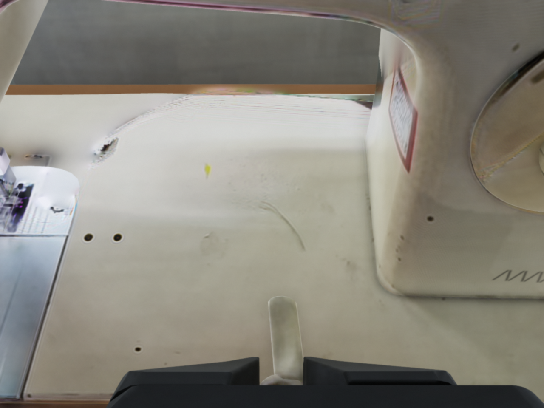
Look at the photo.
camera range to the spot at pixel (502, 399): 9 centimeters.
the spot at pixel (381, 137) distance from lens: 25 centimeters.
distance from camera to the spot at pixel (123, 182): 29 centimeters.
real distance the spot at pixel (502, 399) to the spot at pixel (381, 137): 17 centimeters.
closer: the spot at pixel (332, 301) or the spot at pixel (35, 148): The spot at pixel (332, 301).
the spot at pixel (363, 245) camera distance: 27 centimeters.
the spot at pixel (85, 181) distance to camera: 30 centimeters.
